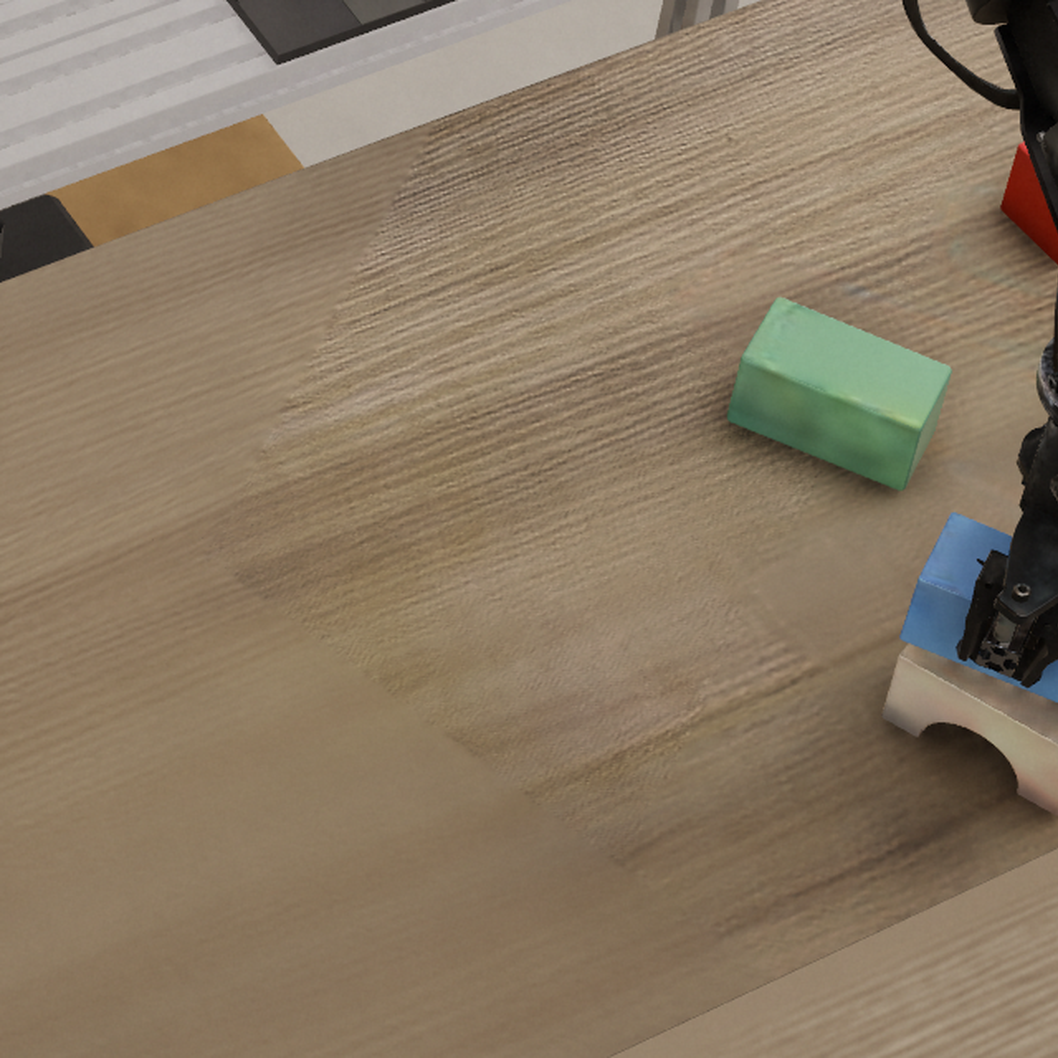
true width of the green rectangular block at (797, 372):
0.04 m
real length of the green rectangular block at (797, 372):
0.06 m
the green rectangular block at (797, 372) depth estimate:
1.86 m
